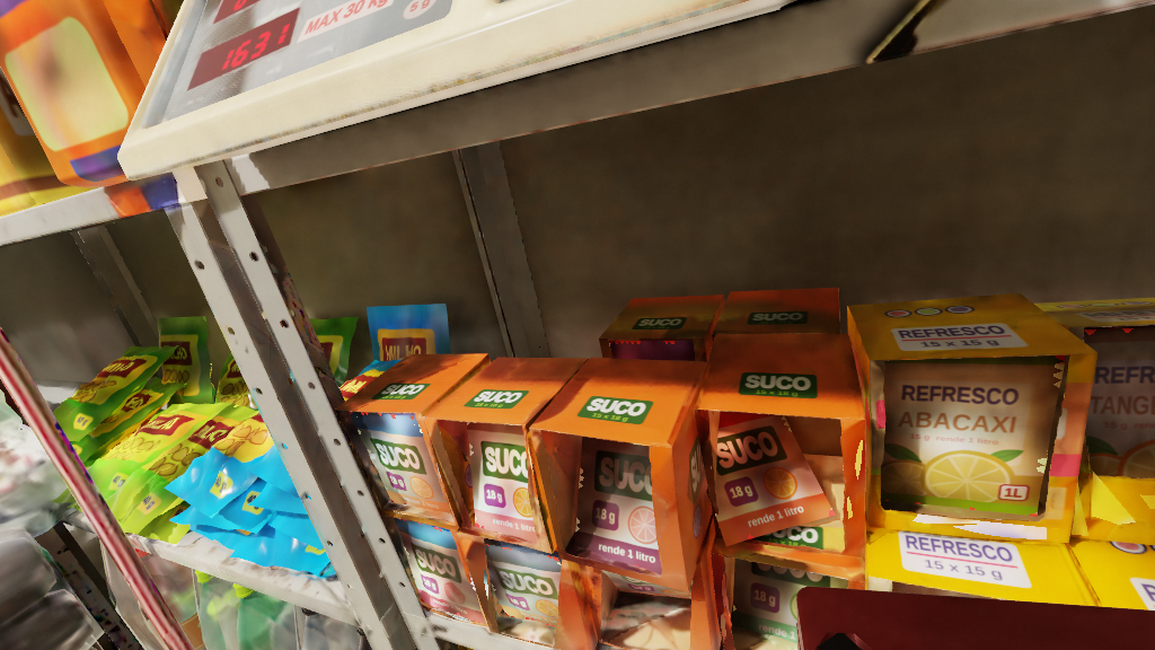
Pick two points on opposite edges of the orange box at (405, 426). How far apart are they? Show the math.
True span ≈ 13.4 cm
Opposite edges: (390, 512), (418, 354)
Span in pixels = sqrt((418 - 390)^2 + (512 - 354)^2) = 160 px
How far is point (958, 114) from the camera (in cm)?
40.8
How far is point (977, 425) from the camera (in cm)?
28.5
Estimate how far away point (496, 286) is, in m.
0.624
